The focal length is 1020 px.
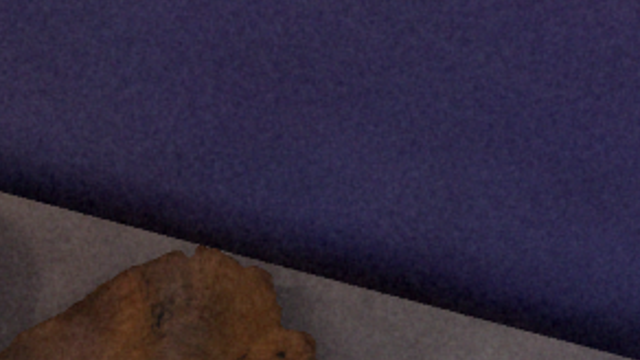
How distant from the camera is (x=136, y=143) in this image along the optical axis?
2.787ft

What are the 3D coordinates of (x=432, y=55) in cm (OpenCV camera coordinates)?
(7.5, -8.3, 70.1)

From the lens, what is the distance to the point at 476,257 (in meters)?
0.869

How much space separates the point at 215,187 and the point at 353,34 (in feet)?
0.760

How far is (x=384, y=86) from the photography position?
0.733 metres

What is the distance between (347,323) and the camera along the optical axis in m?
0.858

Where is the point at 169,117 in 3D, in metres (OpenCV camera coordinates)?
(-0.120, -0.050, 0.813)

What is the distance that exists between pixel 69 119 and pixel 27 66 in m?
0.062

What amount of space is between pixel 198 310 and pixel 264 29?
24.4cm

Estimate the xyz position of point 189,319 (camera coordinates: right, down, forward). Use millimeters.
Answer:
(-105, 112, 813)

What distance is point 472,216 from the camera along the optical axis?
827mm

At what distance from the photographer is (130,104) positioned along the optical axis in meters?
0.811

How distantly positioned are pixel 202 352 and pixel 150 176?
0.168 metres

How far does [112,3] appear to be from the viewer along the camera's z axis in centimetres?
72.6

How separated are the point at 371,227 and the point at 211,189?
140mm

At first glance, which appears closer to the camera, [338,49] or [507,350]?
[338,49]

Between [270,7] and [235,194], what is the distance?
0.731 ft

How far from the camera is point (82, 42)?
76.6 cm

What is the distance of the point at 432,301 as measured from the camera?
3.074 ft
